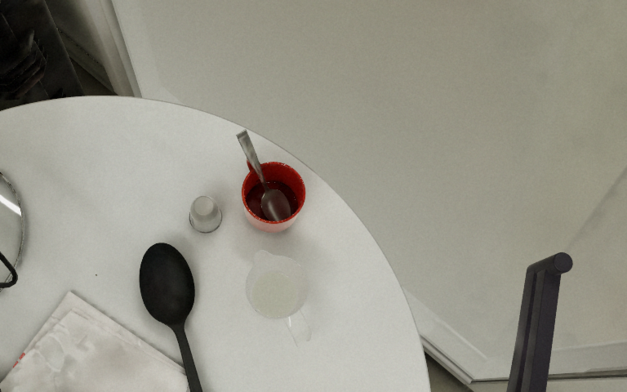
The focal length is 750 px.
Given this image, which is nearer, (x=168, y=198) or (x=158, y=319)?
(x=158, y=319)

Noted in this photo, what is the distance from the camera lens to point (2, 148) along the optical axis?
105.8cm

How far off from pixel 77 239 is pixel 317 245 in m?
0.334

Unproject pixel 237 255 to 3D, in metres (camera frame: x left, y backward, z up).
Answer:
(0.106, -1.052, -0.083)

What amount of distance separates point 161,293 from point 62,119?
293 millimetres

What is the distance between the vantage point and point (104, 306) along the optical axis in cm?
101.7

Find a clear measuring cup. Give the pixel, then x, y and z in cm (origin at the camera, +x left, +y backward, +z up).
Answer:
[279, 287], at (4.7, -104.5, -12.9)

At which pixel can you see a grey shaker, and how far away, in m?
[200, 207], 0.992 m

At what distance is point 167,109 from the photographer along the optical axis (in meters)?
1.096

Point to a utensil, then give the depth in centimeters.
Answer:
[273, 204], 105.5 centimeters

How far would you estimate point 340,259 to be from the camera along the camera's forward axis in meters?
1.065

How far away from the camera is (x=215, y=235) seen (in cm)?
105.6

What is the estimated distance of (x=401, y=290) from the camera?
106.2 centimetres

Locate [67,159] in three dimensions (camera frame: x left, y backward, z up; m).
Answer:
(0.351, -1.063, 0.052)

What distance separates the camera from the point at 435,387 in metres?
1.753

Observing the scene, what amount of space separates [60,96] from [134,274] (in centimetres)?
69.8

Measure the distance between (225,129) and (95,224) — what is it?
23.0 cm

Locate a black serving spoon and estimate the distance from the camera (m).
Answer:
(165, 282), 1.027 m

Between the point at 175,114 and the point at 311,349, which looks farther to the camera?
the point at 175,114

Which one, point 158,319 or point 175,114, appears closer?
point 158,319

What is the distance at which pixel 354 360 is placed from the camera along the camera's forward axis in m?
1.031
